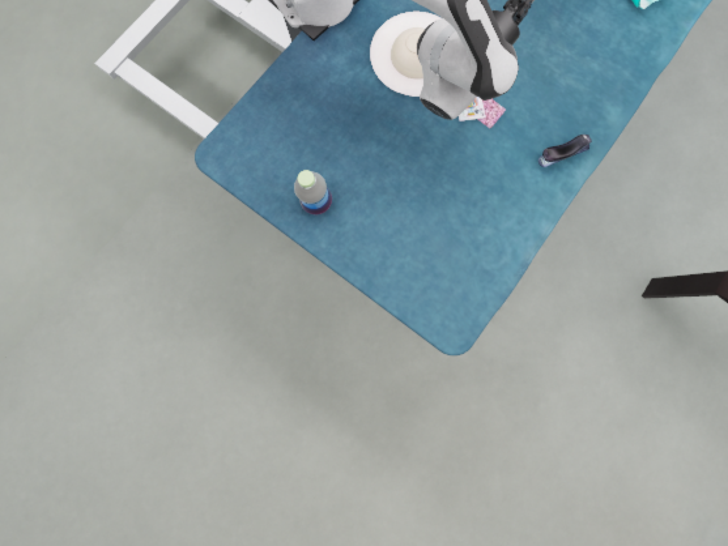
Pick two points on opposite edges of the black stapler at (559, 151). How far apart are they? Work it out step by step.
Physical size ≈ 11.5 cm
Edge pixels: (538, 160), (590, 139)
Apparent size = √((590 - 538)² + (160 - 139)²) = 56 px
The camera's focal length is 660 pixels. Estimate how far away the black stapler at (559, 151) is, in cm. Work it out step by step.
Depth = focal length × physical size / apparent size = 660 × 11.5 / 56 = 135.5 cm
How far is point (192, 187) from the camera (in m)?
2.10
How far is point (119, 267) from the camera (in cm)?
202.4
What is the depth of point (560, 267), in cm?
206.7
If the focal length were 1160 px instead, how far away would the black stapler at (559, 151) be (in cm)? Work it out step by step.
Depth = focal length × physical size / apparent size = 1160 × 11.5 / 56 = 238.2 cm
